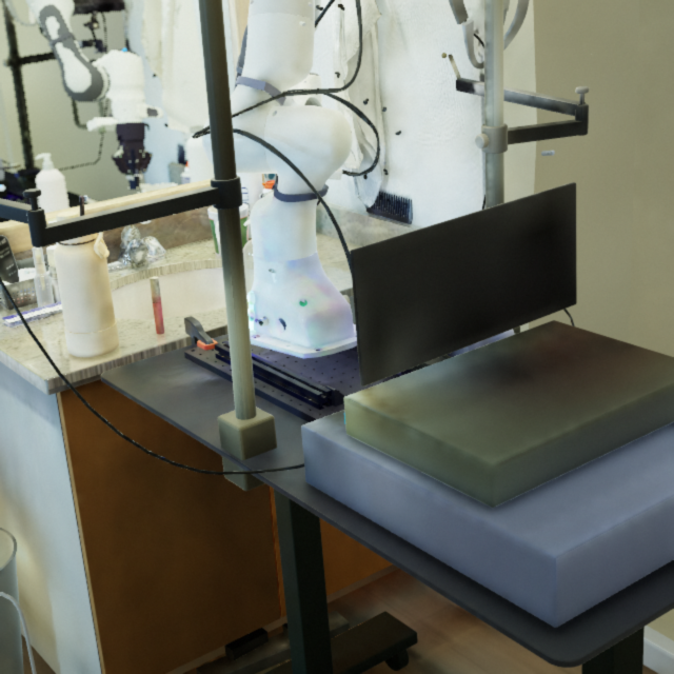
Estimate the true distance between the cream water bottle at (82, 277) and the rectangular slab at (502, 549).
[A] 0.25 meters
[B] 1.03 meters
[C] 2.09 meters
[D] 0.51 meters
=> [B] 1.03 meters
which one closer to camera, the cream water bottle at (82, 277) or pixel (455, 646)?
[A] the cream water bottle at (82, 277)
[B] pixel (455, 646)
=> [A] the cream water bottle at (82, 277)
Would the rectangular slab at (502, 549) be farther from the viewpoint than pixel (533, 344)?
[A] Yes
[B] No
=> [B] No
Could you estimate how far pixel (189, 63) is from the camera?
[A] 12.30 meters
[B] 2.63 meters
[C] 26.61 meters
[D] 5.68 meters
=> [B] 2.63 meters
